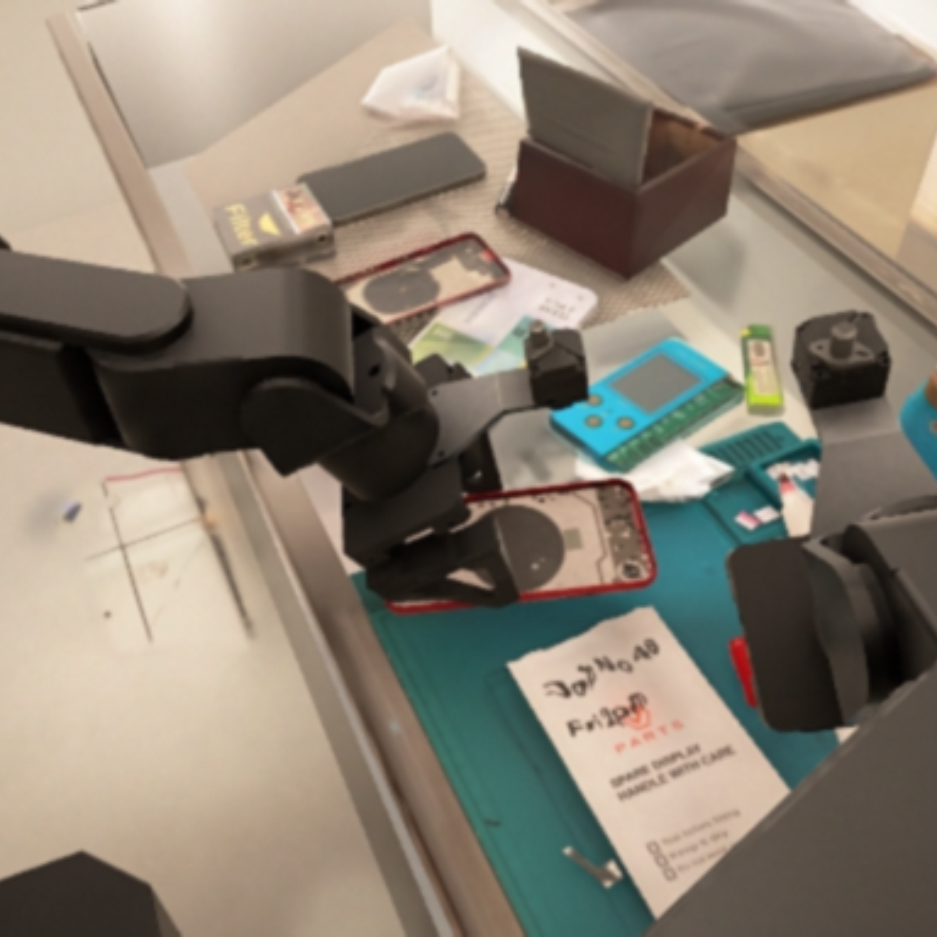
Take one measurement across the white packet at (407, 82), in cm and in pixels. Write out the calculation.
Physical size ~ 8.0 cm
Endpoints: (373, 82), (455, 82)
Apparent size = 455 - 373 = 82 px
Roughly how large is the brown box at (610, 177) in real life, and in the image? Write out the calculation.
Physical size ~ 16.4 cm
Endpoints: (520, 140), (714, 221)
Apparent size = sqrt((714 - 520)**2 + (221 - 140)**2) = 210 px
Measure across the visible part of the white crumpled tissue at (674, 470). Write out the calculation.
Physical size ~ 9.3 cm
Endpoints: (576, 470), (733, 470)
Apparent size = 733 - 576 = 157 px
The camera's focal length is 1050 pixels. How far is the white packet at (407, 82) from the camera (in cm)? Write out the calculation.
Distance from the camera = focal length * physical size / apparent size = 1050 * 8.0 / 82 = 102.4 cm
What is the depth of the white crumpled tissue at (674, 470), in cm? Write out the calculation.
Distance from the camera = focal length * physical size / apparent size = 1050 * 9.3 / 157 = 62.2 cm
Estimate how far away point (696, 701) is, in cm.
54.4
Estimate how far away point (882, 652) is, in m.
0.265
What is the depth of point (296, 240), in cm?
84.2
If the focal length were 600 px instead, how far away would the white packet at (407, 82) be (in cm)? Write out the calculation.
Distance from the camera = focal length * physical size / apparent size = 600 * 8.0 / 82 = 58.5 cm
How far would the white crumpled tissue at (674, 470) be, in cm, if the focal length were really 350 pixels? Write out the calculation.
Distance from the camera = focal length * physical size / apparent size = 350 * 9.3 / 157 = 20.7 cm
